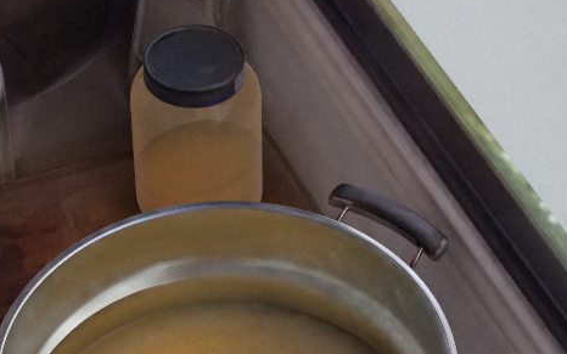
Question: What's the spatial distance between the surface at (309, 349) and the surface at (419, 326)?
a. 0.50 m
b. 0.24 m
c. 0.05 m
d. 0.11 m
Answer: d

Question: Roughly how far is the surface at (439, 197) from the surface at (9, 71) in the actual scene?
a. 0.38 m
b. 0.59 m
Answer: b

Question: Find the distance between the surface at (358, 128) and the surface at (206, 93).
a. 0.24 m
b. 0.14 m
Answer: b

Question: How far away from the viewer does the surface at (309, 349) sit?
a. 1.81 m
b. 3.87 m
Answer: a

